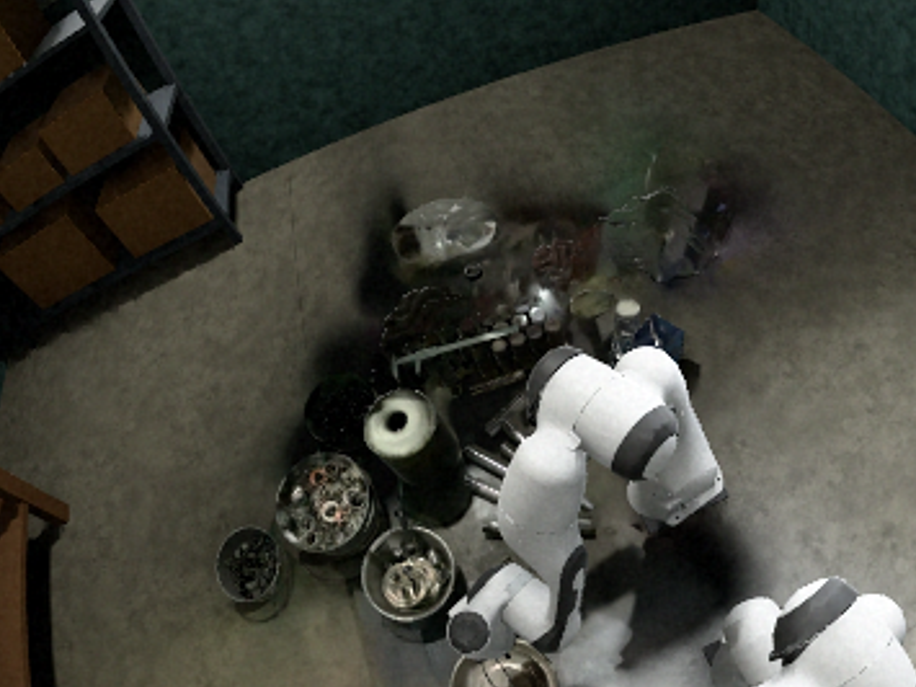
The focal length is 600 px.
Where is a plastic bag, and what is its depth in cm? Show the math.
Position in the image: (424, 246)
Endpoints: (392, 247), (492, 213)
Span in pixels = sqrt((492 - 392)^2 + (247 - 213)^2) = 106 px
True span: about 33.7 cm
Distance = focal length * true span / span in pixels = 600 * 33.7 / 106 = 190.8 cm
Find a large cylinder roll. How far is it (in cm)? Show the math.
Position in the image: (408, 453)
Endpoints: (387, 464), (438, 413)
Span in pixels = sqrt((438 - 387)^2 + (464 - 413)^2) = 72 px
True span: about 16.4 cm
Distance = focal length * true span / span in pixels = 600 * 16.4 / 72 = 136.7 cm
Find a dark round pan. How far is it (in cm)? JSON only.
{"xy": [316, 393], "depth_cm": 154.7}
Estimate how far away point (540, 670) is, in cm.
112.7
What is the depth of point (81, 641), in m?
1.244
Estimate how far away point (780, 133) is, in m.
1.951
